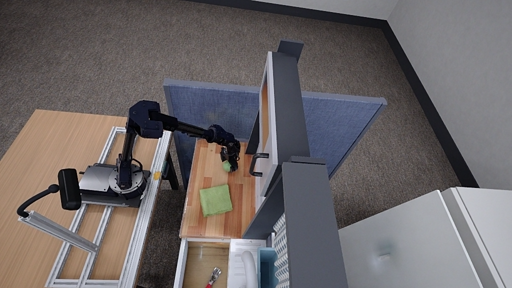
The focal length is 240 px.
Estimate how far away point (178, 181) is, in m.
1.456
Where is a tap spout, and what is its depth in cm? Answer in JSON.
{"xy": [252, 275], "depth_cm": 55.9}
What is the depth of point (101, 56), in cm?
195.8
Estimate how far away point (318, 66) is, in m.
2.281
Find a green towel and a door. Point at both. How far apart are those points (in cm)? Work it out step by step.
Green towel: pixel (220, 201), depth: about 87.1 cm
Door: pixel (268, 149), depth: about 48.2 cm
Offset across the image: about 24.6 cm
Depth offset = 87.1 - 48.2 = 38.9 cm
Total distance = sqrt(offset across the image^2 + depth offset^2) = sqrt(24.6^2 + 38.9^2) = 46.0 cm
